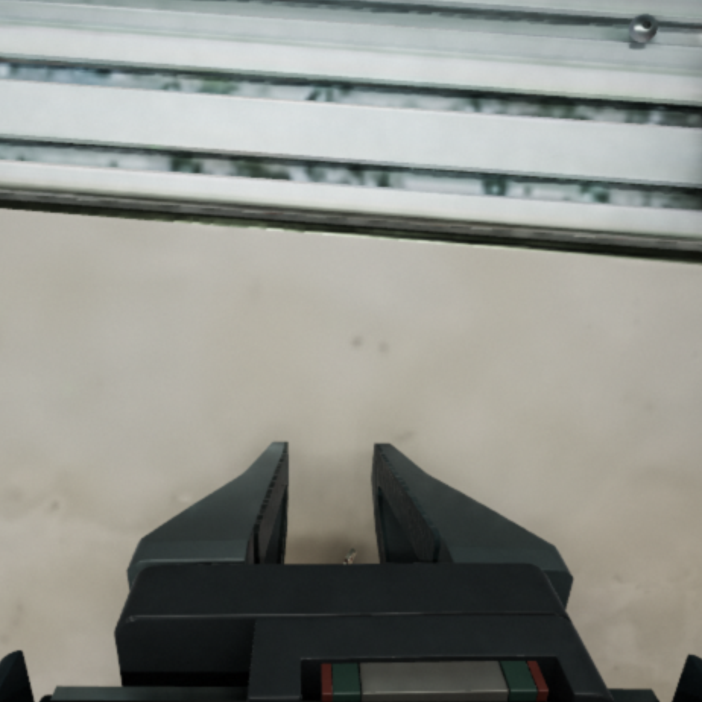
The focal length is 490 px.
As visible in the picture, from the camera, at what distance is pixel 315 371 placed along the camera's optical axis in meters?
0.183

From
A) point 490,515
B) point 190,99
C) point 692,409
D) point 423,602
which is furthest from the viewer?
point 692,409

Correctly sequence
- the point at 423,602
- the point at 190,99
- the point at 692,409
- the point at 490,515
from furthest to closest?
the point at 692,409
the point at 190,99
the point at 490,515
the point at 423,602

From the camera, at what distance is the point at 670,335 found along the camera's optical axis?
7.48 inches

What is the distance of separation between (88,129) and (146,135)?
0.022 metres

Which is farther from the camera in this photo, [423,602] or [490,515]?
[490,515]

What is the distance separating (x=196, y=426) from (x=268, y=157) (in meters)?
0.103

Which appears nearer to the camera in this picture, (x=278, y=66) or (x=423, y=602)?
(x=423, y=602)

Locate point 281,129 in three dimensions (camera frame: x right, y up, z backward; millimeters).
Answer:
(-26, 81, -173)

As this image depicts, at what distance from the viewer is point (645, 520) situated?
196 mm

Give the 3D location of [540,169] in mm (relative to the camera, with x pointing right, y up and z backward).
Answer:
(69, 67, -180)

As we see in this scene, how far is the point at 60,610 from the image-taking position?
0.610ft

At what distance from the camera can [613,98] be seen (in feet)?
0.590

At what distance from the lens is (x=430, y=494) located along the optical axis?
115mm

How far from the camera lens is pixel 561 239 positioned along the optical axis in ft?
0.678

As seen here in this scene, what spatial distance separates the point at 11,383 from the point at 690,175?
10.28 inches

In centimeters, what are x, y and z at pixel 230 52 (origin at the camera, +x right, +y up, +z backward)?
(-4.4, 10.9, -16.9)

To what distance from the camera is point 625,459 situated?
193 mm

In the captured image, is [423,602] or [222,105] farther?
[222,105]

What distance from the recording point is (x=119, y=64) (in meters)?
0.167

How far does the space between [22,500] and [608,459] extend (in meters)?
0.217

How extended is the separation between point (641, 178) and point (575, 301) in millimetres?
51

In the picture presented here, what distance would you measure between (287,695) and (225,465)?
0.125m
